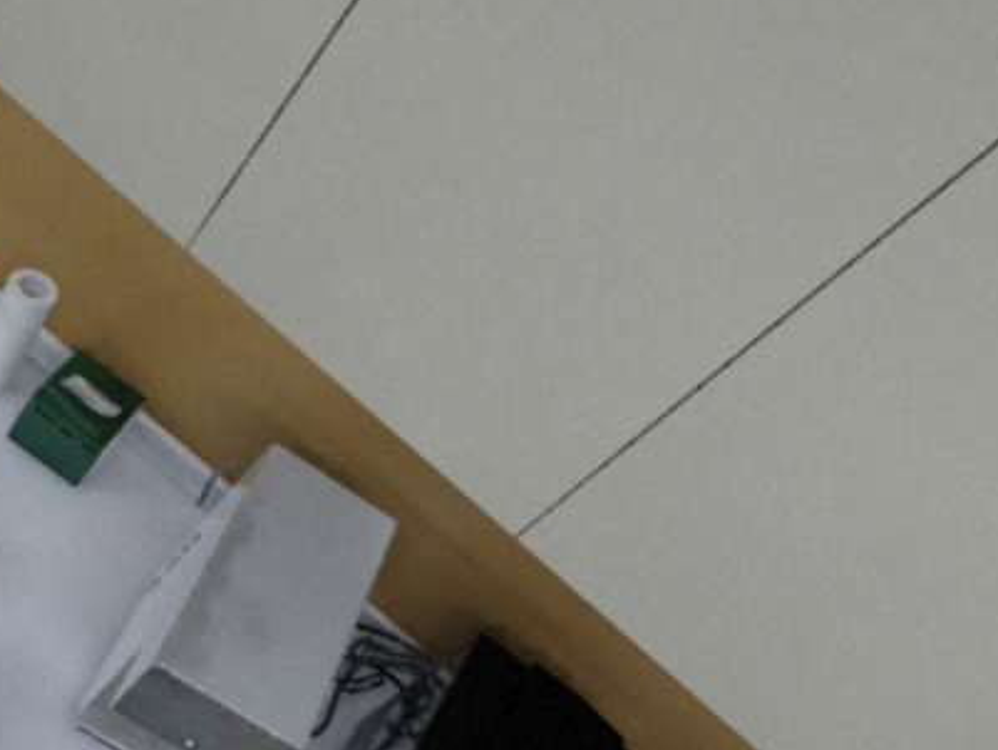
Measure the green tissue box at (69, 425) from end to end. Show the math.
Real size ≈ 15.3 cm
Edge pixels: (42, 462), (111, 370)
Size in the image = sqrt((111 - 42)^2 + (462 - 370)^2) = 115 px
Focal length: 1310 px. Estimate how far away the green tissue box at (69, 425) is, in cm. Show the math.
Distance from the camera = focal length * real size / size in the image = 1310 * 15.3 / 115 = 174.3 cm
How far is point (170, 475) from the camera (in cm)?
187.1
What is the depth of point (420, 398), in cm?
119.5
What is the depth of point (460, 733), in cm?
150.4
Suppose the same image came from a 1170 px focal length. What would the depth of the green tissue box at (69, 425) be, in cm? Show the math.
Distance from the camera = focal length * real size / size in the image = 1170 * 15.3 / 115 = 155.7 cm
